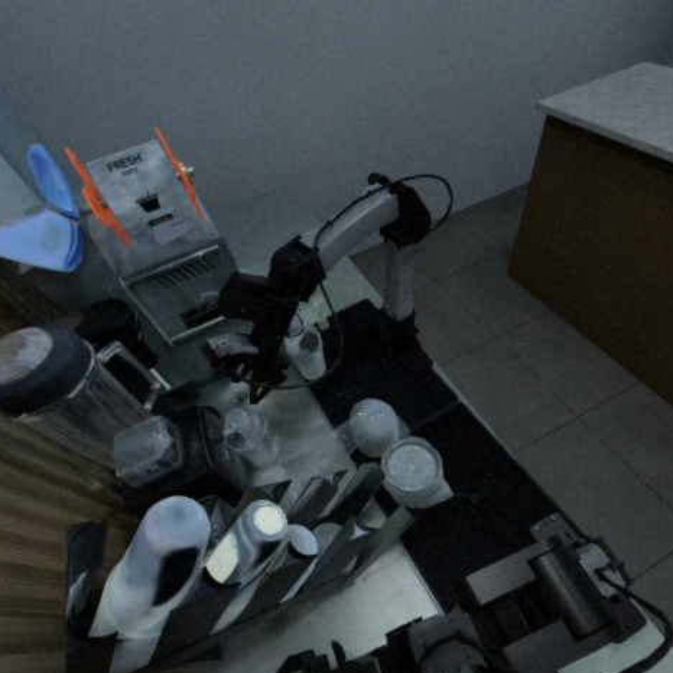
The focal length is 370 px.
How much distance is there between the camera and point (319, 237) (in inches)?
24.52

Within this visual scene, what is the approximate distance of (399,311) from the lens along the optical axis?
33.36 inches

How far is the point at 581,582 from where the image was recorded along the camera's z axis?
1.034 feet

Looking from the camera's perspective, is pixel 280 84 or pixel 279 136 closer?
pixel 280 84

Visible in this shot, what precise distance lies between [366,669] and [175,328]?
0.744 metres

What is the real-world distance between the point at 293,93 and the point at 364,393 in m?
1.779

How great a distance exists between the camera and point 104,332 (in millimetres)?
635

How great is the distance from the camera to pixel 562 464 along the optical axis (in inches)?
61.00

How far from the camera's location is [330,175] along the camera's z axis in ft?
7.774

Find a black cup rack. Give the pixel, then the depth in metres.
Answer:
(90, 657), 0.317 metres

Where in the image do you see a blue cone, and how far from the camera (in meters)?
(54, 240), 0.627 meters

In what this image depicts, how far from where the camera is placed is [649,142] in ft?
4.396

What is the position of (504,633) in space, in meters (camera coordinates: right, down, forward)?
(0.162, 0.286, 0.318)

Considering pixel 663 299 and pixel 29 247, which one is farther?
pixel 663 299

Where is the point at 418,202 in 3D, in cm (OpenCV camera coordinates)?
(14.7, -23.2, 66.9)

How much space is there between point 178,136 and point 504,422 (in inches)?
83.66

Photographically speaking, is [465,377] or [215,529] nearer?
[215,529]

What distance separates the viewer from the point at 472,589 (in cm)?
32.9

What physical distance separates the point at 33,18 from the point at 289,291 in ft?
5.765
